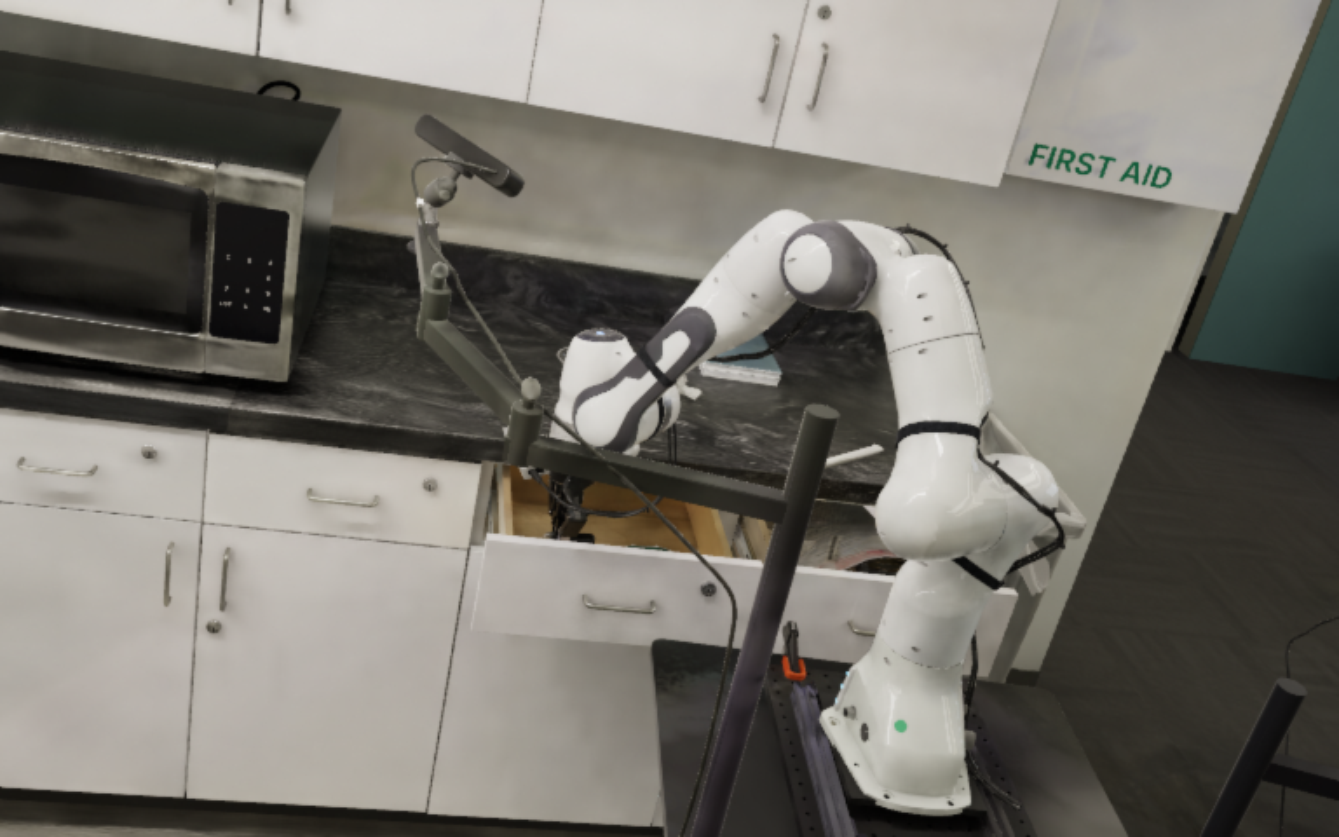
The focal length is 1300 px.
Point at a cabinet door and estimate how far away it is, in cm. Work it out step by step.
Location: (304, 644)
Edge pixels: (195, 659), (446, 685)
Span in pixels = sqrt((446 - 195)^2 + (685 - 659)^2) = 252 px
Physical span ≈ 40.7 cm
Depth = focal length * physical span / span in pixels = 1300 * 40.7 / 252 = 210.0 cm
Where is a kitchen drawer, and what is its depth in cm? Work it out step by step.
Location: (387, 504)
Edge pixels: (206, 475), (475, 505)
Span in pixels = sqrt((475 - 206)^2 + (505 - 475)^2) = 271 px
Physical span ≈ 40.9 cm
Depth = focal length * physical span / span in pixels = 1300 * 40.9 / 271 = 196.2 cm
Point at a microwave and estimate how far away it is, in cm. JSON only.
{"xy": [171, 196], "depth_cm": 182.1}
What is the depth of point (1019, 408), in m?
2.825
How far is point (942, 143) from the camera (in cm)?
219.0
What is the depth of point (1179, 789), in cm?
301.7
